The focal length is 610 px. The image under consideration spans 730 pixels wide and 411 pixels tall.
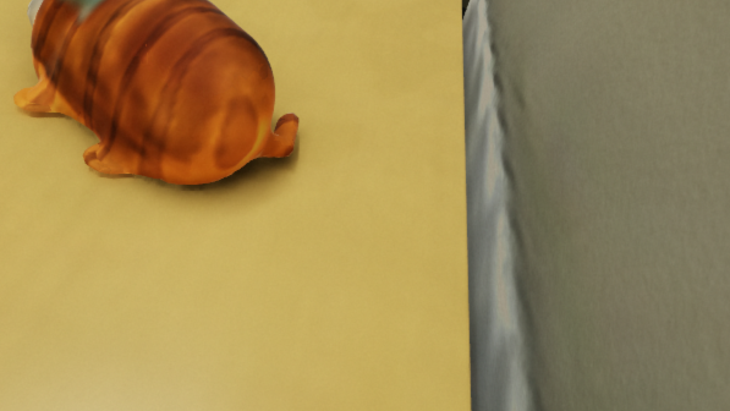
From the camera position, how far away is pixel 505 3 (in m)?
0.236

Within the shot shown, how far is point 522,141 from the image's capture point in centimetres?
16.9

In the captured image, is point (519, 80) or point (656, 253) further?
point (519, 80)

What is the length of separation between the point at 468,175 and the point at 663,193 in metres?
0.132

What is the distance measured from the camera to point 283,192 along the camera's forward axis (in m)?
0.138

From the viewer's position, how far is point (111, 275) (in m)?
0.110

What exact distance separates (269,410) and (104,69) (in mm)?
77

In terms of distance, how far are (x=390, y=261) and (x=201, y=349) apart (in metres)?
0.045

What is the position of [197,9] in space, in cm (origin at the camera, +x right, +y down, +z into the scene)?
(-3.5, -4.1, 12.6)

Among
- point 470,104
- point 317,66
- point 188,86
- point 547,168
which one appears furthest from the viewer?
point 470,104

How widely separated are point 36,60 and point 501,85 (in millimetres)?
141

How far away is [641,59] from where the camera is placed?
111mm

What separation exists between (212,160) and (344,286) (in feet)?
0.123

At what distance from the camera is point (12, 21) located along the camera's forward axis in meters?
0.162

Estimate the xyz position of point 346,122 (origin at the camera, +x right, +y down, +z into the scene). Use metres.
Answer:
(-0.005, -0.022, 0.165)

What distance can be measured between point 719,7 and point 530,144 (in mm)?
73

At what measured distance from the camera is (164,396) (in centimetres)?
9.6

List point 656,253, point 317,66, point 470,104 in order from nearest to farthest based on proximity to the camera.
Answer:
1. point 656,253
2. point 317,66
3. point 470,104

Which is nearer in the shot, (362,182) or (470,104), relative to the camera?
(362,182)

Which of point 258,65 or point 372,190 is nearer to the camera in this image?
point 258,65

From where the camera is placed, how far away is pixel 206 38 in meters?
0.121

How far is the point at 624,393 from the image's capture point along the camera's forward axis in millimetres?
89

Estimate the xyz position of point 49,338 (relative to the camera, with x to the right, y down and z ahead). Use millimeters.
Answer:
(-51, 22, 98)
